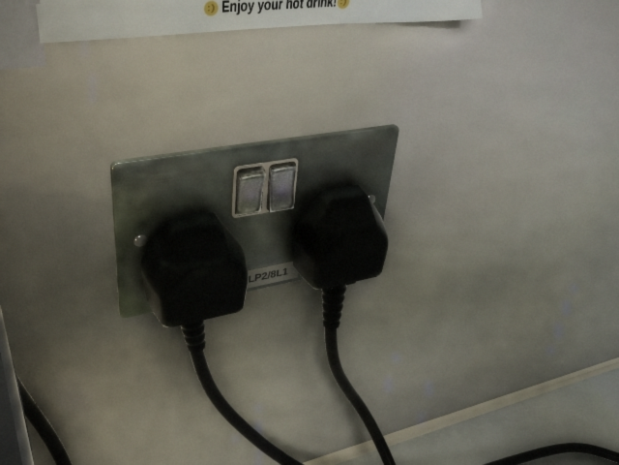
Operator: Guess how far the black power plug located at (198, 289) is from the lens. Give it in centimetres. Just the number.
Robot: 34.2
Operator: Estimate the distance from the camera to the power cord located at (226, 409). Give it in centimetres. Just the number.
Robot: 39.9
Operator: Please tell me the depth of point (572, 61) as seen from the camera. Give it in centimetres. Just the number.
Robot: 41.2
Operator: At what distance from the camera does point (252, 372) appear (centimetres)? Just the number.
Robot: 43.0
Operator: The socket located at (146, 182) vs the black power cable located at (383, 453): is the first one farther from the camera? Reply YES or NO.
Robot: NO
